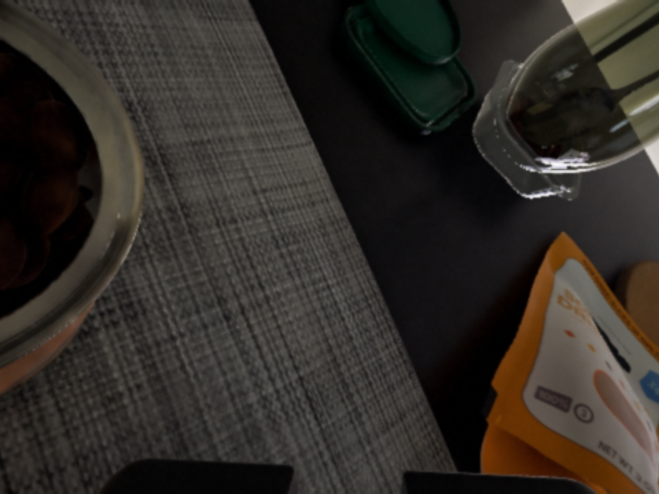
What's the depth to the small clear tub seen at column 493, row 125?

Approx. 28.2 centimetres

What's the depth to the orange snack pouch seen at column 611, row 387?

Approx. 21.8 centimetres

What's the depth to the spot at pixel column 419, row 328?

Approx. 21.7 centimetres

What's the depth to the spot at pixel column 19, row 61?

Approx. 10.1 centimetres

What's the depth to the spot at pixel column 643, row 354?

Approx. 30.2 centimetres

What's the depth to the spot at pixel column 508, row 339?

Approx. 25.2 centimetres

